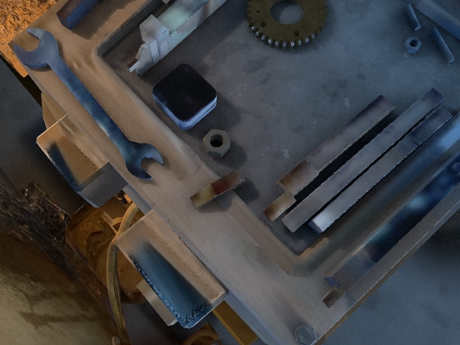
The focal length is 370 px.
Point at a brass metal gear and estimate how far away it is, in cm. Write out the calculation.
Location: (315, 25)
Endpoints: (248, 23), (325, 23)
Apparent span = 325 − 248 = 77 px
Real span ≈ 7.5 cm
Distance from the camera = focal length × real span ÷ apparent span = 370 × 7.5 ÷ 77 = 36.0 cm
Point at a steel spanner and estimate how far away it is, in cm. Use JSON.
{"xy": [134, 150], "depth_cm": 34.8}
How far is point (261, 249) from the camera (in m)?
0.33
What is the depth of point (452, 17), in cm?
35.2
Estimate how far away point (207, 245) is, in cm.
32.9
